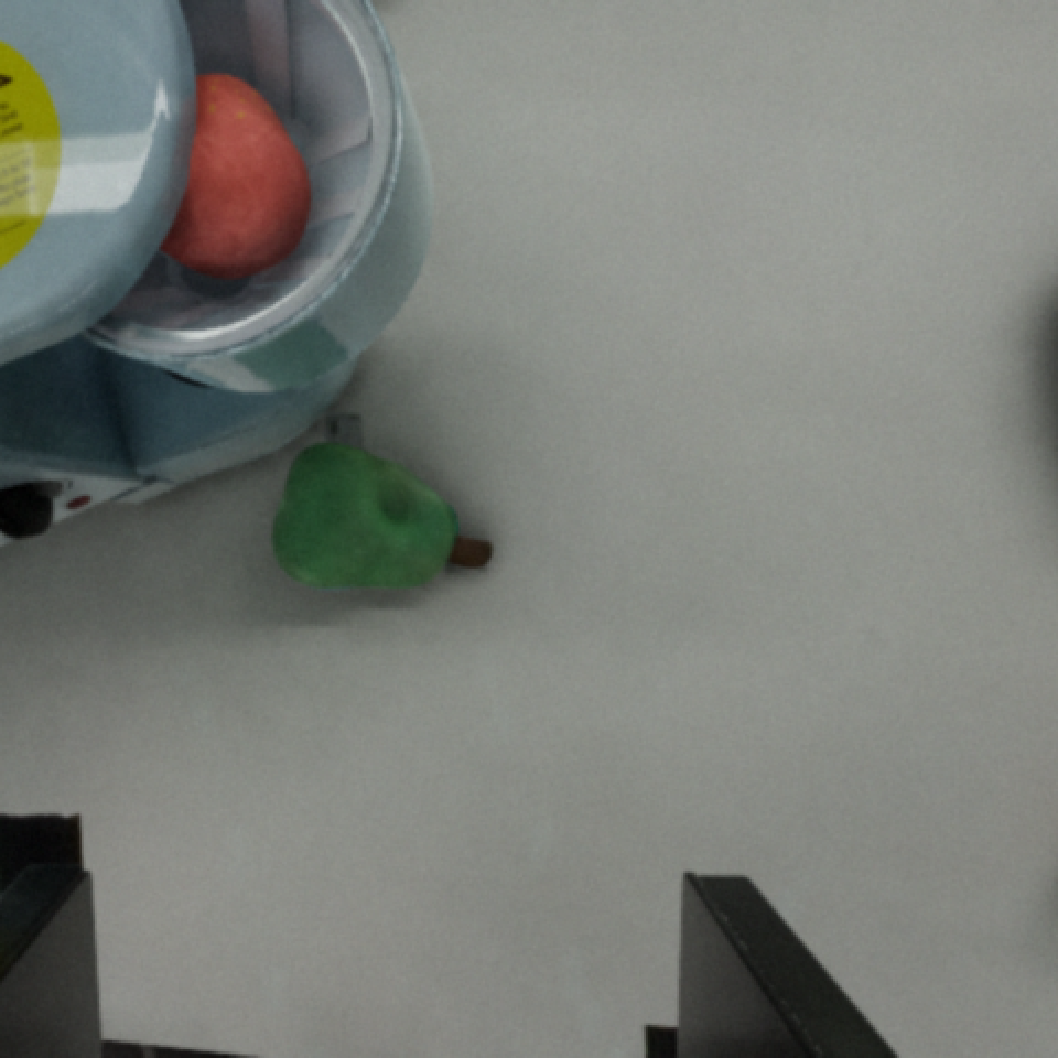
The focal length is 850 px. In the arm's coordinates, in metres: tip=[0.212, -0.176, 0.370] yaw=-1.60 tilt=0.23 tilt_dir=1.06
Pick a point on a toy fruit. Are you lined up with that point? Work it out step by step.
Toy fruit: pixel (228, 195)
Where the gripper would land: (536, 639)
Error right in the picture ≈ -0.068 m
Error up in the picture ≈ 0.133 m
Picture right, in the arm's axes = (cos(yaw), sin(yaw)) = (cos(-1.60), sin(-1.60)) = (-0.029, -1.000)
Picture up, in the arm's axes = (-sin(yaw), cos(yaw)) = (1.000, -0.029)
Move = error right · picture right + error up · picture up = -0.068 · (-0.029, -1.000) + 0.133 · (1.000, -0.029) = (0.135, 0.064) m
Goal = tip + move = (0.212, -0.176) + (0.135, 0.064) = (0.347, -0.112) m
Length of the move = √(0.135² + 0.064²) = 0.149 m
Lined up (within 0.02 m)? 0.149 ≥ 0.02, so no
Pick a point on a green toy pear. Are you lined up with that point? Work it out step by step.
Green toy pear: pixel (325, 501)
Where the gripper would land: (536, 639)
Error right in the picture ≈ -0.082 m
Error up in the picture ≈ 0.062 m
Picture right, in the arm's axes = (cos(yaw), sin(yaw)) = (cos(-1.60), sin(-1.60)) = (-0.029, -1.000)
Picture up, in the arm's axes = (-sin(yaw), cos(yaw)) = (1.000, -0.029)
Move = error right · picture right + error up · picture up = -0.082 · (-0.029, -1.000) + 0.062 · (1.000, -0.029) = (0.064, 0.080) m
Goal = tip + move = (0.212, -0.176) + (0.064, 0.080) = (0.276, -0.096) m
Length of the move = √(0.064² + 0.080²) = 0.102 m
Lined up (within 0.02 m)? 0.102 ≥ 0.02, so no
